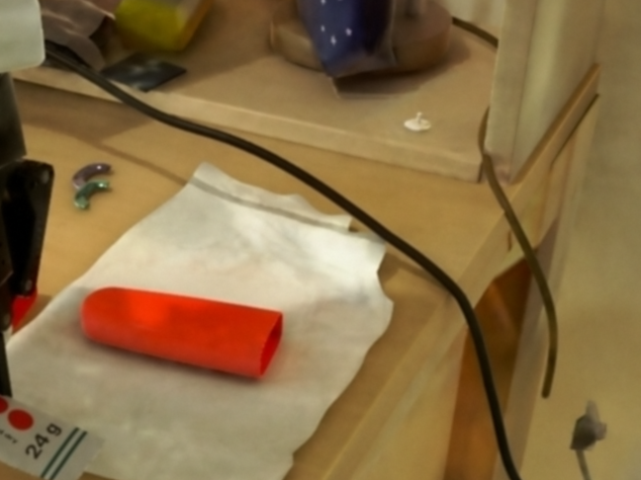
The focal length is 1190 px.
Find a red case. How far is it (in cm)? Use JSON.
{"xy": [218, 324], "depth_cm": 61.2}
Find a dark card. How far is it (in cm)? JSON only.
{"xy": [160, 73], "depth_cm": 88.0}
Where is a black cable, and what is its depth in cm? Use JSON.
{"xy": [348, 203], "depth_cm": 67.9}
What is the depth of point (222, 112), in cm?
84.5
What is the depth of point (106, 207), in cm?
75.7
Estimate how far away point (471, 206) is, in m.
0.760
